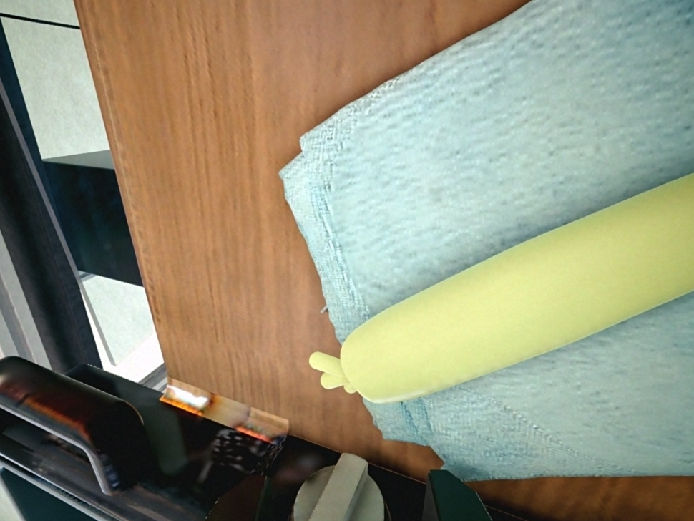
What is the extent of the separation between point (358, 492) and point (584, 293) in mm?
88

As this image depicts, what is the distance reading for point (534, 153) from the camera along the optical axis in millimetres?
72

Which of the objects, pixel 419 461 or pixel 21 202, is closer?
pixel 419 461

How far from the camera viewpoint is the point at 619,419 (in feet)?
0.277

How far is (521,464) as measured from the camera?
0.100 meters

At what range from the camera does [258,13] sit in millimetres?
89

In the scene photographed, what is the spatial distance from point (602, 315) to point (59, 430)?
159 mm

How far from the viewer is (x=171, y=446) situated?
14.5cm

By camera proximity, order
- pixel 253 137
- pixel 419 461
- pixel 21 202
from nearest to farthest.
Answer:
pixel 253 137, pixel 419 461, pixel 21 202

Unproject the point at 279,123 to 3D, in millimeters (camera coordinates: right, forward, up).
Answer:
(-18, 98, 36)

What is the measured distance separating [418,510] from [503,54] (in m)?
0.128

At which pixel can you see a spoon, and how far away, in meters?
(660, 252), 0.058 meters

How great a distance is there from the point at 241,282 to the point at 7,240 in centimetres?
22.1

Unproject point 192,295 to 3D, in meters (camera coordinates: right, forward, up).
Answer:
(-0.057, 0.138, -0.013)

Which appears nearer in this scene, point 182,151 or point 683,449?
point 683,449

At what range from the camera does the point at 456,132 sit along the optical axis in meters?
0.075

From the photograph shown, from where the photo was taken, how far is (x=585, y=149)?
68 millimetres

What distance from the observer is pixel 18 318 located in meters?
0.221
